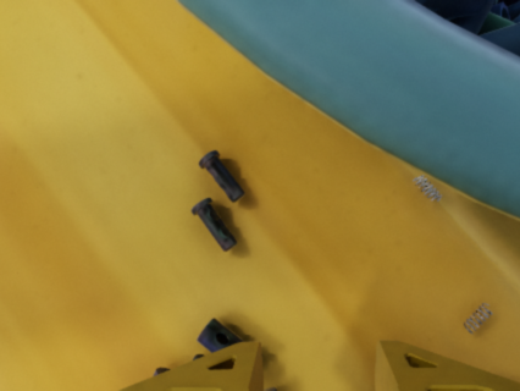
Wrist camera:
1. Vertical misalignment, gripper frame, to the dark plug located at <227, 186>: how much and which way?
1.9 centimeters up
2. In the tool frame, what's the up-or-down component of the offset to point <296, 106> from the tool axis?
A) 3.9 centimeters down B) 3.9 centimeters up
B) 3.9 centimeters up
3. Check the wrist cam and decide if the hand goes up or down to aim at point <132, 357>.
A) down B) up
A) down
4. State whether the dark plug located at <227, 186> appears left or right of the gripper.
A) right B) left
B) left
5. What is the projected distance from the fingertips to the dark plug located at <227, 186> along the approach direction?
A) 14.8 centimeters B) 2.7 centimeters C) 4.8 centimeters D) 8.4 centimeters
C) 4.8 centimeters
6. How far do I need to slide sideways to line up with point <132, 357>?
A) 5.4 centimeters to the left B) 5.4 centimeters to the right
A) 5.4 centimeters to the left
